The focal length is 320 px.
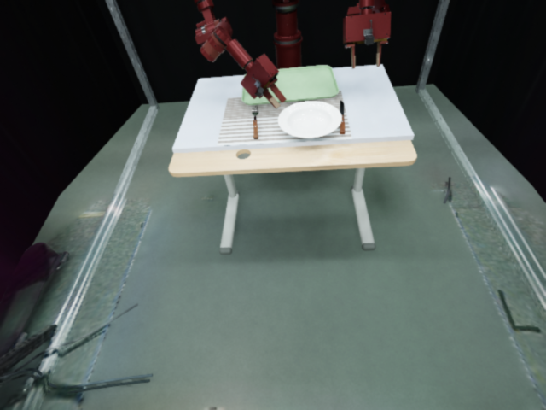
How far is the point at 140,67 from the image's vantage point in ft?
7.577

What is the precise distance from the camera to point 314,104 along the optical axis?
112.4 centimetres

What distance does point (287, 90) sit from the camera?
127.1 cm

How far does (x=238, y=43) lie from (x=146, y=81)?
5.370ft

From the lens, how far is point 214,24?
1266 mm

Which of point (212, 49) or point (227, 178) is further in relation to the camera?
point (227, 178)

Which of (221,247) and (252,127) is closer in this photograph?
(252,127)

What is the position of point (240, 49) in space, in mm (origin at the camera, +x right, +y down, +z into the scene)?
(-109, -513, 1047)

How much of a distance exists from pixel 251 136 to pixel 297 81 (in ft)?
1.286

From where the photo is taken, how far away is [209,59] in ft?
3.547

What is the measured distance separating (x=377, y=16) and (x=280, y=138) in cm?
48.2

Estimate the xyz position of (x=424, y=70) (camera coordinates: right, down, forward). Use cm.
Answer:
(108.6, -96.4, 226.8)

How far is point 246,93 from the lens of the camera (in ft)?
4.205

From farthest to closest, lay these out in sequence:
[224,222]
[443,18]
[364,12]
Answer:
[443,18] → [224,222] → [364,12]

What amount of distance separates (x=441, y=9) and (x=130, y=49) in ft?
6.792

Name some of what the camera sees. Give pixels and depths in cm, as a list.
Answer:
- white deep plate [317,124]: 109.1 cm

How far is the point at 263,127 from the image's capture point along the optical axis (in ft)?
3.672

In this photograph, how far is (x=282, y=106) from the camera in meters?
1.199
